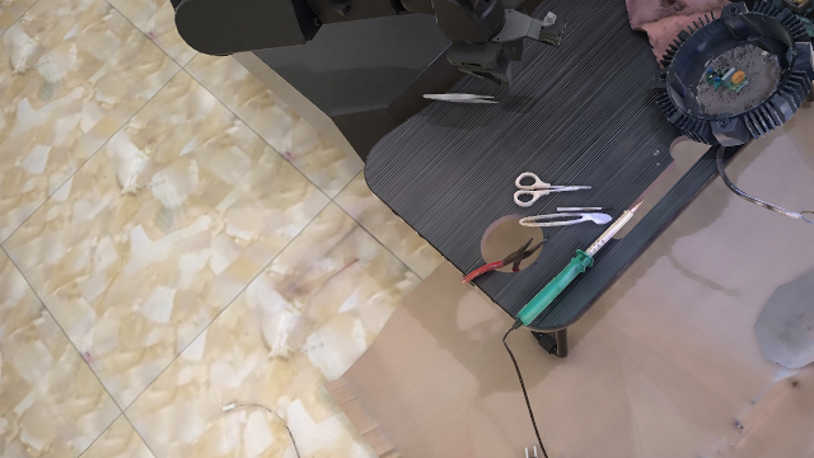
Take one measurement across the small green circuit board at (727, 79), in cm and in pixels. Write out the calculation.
True span ≈ 4.9 cm
Endpoints: (705, 78), (747, 80)
Span in pixels = sqrt((747 - 705)^2 + (80 - 78)^2) = 42 px
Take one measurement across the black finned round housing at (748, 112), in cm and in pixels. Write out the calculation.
True span ≈ 14.9 cm
Endpoints: (662, 112), (795, 112)
Span in pixels = 795 - 662 = 133 px
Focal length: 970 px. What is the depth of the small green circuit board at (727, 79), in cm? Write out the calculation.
Depth = focal length * true span / span in pixels = 970 * 4.9 / 42 = 113.2 cm
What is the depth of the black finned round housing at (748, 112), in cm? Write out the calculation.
Depth = focal length * true span / span in pixels = 970 * 14.9 / 133 = 108.7 cm
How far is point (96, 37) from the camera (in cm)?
208.6
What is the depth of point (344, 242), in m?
1.61
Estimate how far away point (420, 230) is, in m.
1.26
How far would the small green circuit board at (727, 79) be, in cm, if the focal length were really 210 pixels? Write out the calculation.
Depth = focal length * true span / span in pixels = 210 * 4.9 / 42 = 24.5 cm
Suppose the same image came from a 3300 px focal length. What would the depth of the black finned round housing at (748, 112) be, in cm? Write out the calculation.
Depth = focal length * true span / span in pixels = 3300 * 14.9 / 133 = 369.7 cm
